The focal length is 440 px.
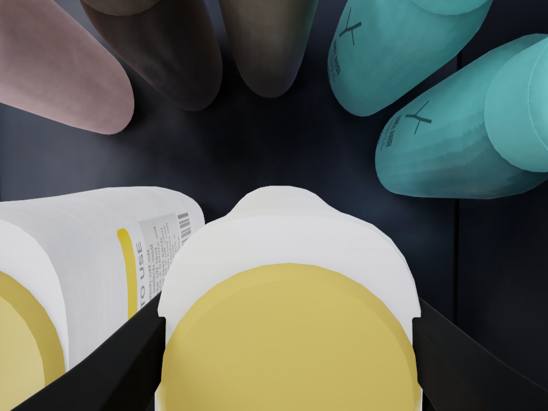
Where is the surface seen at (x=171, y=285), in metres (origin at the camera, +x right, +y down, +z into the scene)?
(-0.017, 0.013, 0.071)

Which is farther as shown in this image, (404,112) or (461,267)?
(461,267)

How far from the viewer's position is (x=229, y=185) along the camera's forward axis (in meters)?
0.292

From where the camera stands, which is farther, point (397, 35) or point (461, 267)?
point (461, 267)

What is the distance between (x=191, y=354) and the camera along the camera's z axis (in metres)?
0.067

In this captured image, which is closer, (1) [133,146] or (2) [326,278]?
(2) [326,278]

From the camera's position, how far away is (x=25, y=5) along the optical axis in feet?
0.502

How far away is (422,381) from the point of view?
6.7cm

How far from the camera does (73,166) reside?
0.953 ft

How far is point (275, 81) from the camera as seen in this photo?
0.229m

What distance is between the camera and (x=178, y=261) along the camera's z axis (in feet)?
0.231

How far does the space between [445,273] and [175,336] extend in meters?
0.265

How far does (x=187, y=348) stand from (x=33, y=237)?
0.116 feet

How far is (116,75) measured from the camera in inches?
9.66

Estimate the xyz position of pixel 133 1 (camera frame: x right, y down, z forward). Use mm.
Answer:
(-45, -65, 140)

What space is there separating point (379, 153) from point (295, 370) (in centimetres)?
21.6

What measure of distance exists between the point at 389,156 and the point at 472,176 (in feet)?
0.289
